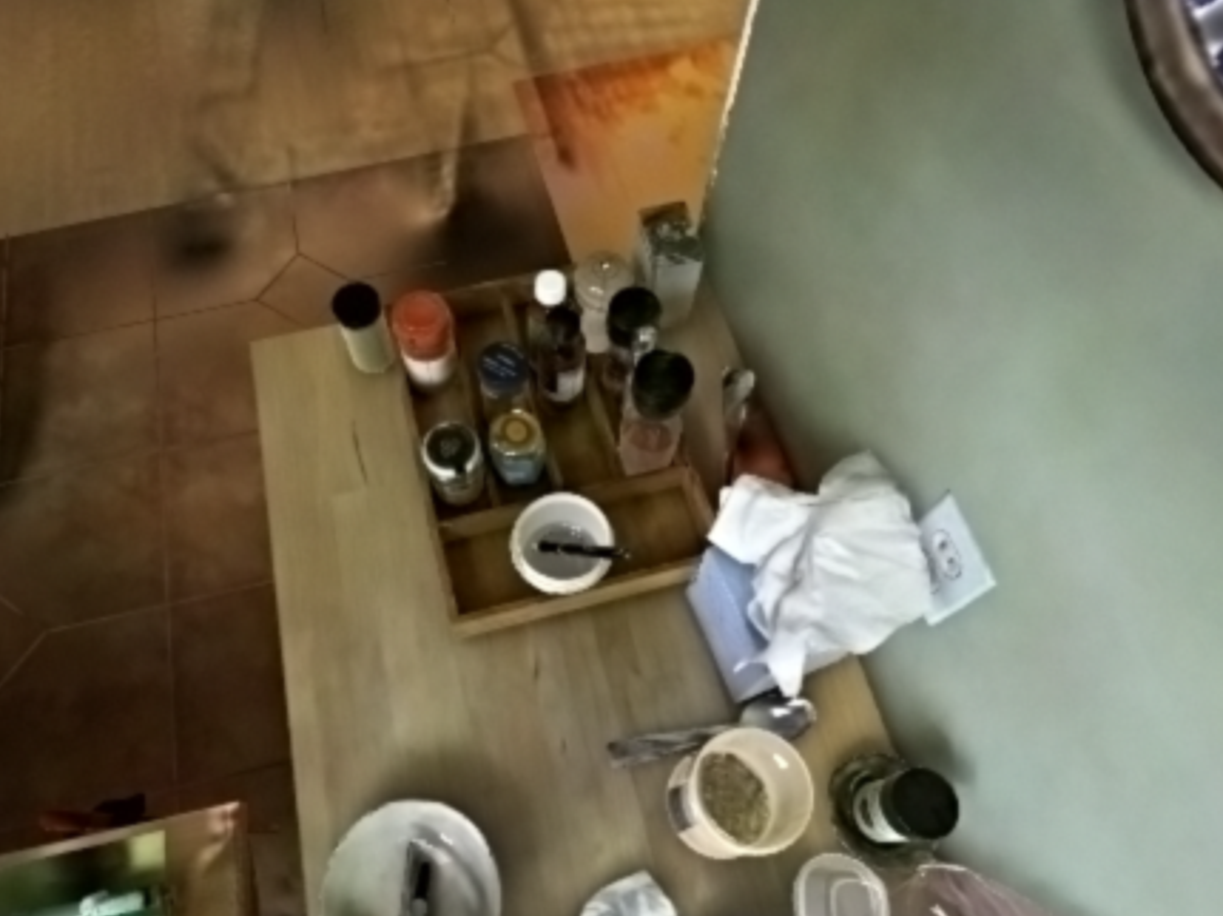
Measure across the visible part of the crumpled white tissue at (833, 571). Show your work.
Physical size ≈ 12.9 cm
Opposite edges: (754, 588), (924, 552)
Apparent size = √((924 − 754)² + (588 − 552)²) = 174 px
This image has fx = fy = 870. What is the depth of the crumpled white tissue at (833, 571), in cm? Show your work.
Distance = focal length × physical size / apparent size = 870 × 12.9 / 174 = 64.5 cm
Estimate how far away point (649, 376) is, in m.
0.74
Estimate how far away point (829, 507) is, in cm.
65.4
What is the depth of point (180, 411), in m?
1.97
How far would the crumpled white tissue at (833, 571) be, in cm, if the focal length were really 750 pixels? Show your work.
Distance = focal length × physical size / apparent size = 750 × 12.9 / 174 = 55.6 cm
